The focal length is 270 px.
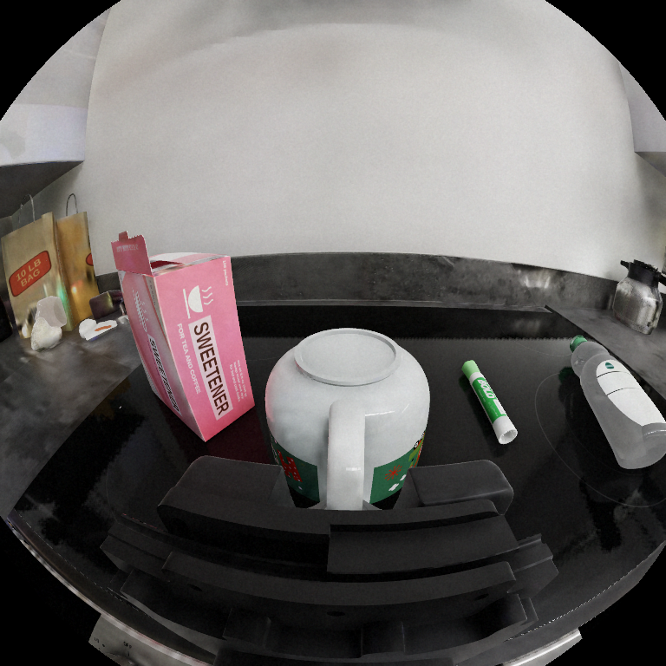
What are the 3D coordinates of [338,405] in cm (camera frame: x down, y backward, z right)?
(3.8, -13.8, 0.3)

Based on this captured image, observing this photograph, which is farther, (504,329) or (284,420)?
(504,329)

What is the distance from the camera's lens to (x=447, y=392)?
0.889ft

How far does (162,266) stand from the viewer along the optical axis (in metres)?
0.250

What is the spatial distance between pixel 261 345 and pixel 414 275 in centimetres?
33.9

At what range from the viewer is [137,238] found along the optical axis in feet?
0.468

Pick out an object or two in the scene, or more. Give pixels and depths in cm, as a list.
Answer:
- paper bag (37, 245): 36.5 cm
- steel carafe (636, 287): 36.4 cm
- pink sweetener box (180, 298): 16.8 cm
- plastic bottle (618, 387): 16.5 cm
- white green cup (320, 438): 13.7 cm
- dark purple container (98, 310): 51.3 cm

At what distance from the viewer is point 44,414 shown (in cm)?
20.7

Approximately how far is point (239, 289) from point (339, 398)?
492 mm

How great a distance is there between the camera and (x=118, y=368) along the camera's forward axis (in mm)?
325

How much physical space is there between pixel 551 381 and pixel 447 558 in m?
0.359

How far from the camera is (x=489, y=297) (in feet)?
1.764

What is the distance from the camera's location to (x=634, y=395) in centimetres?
14.4

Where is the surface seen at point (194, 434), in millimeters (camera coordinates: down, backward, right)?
(94, -219, -129)

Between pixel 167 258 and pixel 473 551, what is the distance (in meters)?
0.252

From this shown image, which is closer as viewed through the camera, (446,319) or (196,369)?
(196,369)

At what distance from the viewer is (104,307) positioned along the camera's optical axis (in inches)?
20.66

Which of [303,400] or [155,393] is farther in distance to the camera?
[155,393]
